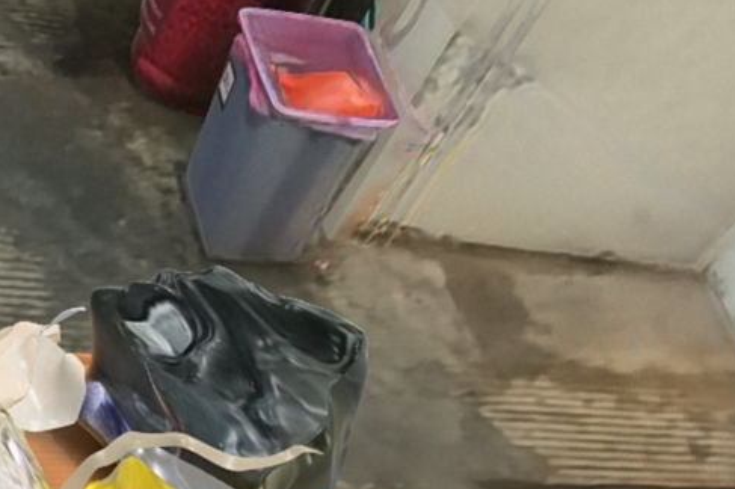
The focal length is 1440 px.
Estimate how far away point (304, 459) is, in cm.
122.7
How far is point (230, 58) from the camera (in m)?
2.513
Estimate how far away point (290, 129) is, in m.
2.375
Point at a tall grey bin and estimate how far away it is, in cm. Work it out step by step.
Pixel: (270, 215)
Opposite edges: (202, 128), (327, 214)
Apparent span = sqrt((327 - 202)**2 + (214 - 128)**2) = 152 px
Physical span ~ 27.8 cm
Depth = focal length * physical span / apparent span = 1440 * 27.8 / 152 = 263.4 cm
